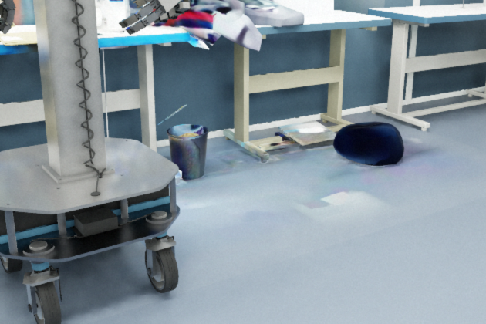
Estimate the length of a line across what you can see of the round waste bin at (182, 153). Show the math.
Physical span ~ 28.9 cm
Edges: (187, 124), (187, 179)
Apparent span = 179 - 124 = 55 px
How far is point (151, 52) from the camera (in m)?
2.966
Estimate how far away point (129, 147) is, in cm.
218.0
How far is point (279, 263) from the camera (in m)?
2.257
